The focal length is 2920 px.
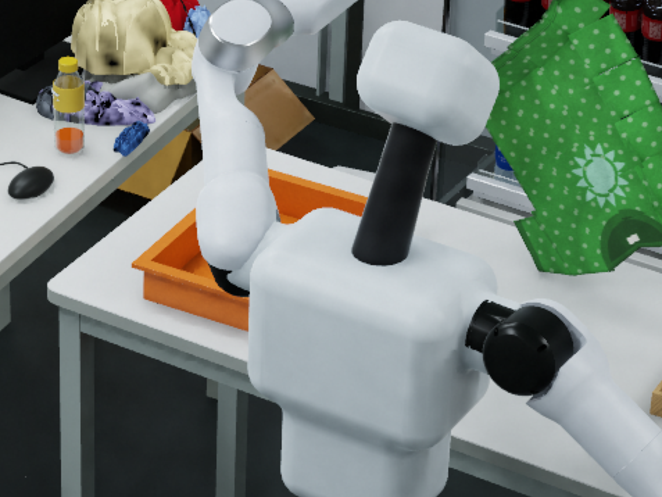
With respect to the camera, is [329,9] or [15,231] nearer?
[329,9]

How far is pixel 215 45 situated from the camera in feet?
13.346

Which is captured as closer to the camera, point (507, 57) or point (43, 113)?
point (507, 57)

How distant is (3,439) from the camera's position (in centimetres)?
556.7

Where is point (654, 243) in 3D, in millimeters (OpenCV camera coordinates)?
(504, -8, 4552)

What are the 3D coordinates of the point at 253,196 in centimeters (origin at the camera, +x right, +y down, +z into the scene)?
(-10.4, -6.9, 388.4)

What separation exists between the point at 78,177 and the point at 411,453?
1.247 m

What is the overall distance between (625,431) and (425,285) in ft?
1.032

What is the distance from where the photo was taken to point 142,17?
16.746 ft

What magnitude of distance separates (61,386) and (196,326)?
31.3 centimetres

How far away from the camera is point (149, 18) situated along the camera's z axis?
5.119 metres

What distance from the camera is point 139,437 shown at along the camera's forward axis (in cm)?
558.8

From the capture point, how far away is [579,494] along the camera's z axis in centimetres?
423.5

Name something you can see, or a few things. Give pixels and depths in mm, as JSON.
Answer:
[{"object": "black computer mouse", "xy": [17, 189], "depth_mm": 4805}, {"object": "tea bottle", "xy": [67, 138], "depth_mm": 4927}]

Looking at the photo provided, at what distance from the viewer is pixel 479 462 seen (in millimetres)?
4337

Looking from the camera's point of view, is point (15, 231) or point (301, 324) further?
point (15, 231)

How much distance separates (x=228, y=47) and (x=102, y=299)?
68.2 centimetres

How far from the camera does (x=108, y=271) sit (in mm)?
4672
